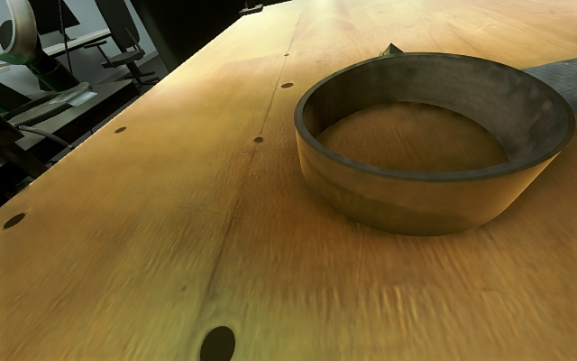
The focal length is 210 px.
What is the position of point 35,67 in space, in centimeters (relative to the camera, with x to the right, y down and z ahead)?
(-34.6, -15.5, 28.8)

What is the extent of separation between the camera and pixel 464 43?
0.16 metres

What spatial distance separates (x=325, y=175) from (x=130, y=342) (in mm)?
73

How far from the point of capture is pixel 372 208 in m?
0.06

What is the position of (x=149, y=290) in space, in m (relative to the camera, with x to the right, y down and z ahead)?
(-0.045, 0.035, 0.068)

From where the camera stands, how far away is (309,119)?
3.80 inches

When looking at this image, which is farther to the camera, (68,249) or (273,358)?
(68,249)

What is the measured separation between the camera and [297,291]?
0.06m

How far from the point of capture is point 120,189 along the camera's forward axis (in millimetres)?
108

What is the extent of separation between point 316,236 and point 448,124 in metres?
0.08

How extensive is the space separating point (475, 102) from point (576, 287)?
0.07 meters

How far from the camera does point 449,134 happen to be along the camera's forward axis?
0.303 feet

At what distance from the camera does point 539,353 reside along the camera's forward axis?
0.04m

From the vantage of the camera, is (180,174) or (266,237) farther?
(180,174)

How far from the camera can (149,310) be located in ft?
0.21

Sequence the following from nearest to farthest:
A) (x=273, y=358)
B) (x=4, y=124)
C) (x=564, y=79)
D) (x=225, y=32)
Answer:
(x=273, y=358), (x=564, y=79), (x=4, y=124), (x=225, y=32)

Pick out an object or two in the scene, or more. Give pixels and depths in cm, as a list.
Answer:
- tape roll (449,80): 9.4 cm

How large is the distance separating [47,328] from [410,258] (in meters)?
0.11
